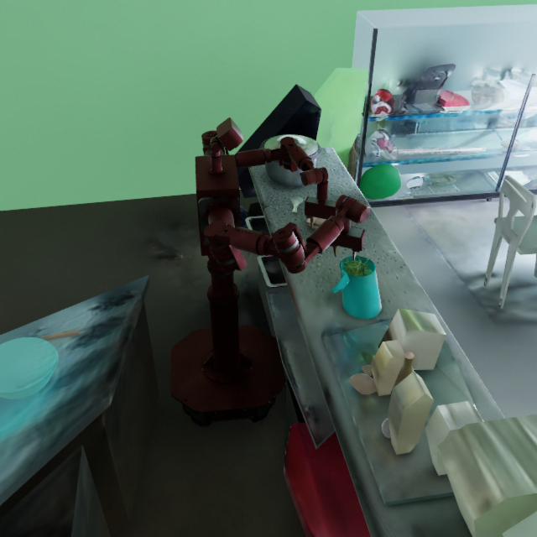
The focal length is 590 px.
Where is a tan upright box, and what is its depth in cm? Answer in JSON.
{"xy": [383, 362], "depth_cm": 177.6}
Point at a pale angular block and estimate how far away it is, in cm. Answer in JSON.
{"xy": [401, 417], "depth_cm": 156.3}
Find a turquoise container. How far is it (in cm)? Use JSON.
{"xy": [360, 289], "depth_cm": 219.2}
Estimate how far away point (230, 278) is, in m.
2.58
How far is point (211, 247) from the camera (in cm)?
200.8
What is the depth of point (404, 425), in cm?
158.5
